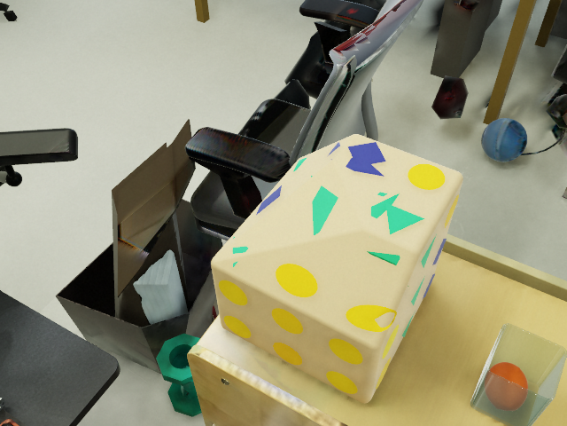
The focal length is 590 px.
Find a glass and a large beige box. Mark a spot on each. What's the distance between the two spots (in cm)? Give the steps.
Glass: pixel (520, 343), depth ≈ 57.3 cm
Large beige box: pixel (318, 278), depth ≈ 52.4 cm
Difference across the image ≈ 21.0 cm
Depth difference = 57.3 − 52.4 = 4.9 cm
Straight-line distance = √(difference across the image² + depth difference²) = √(21.0² + 4.9²) = 21.6 cm
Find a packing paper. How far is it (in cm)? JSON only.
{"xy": [163, 296], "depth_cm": 145.8}
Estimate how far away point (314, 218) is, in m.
0.54
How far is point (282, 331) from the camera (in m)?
0.57
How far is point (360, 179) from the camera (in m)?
0.55
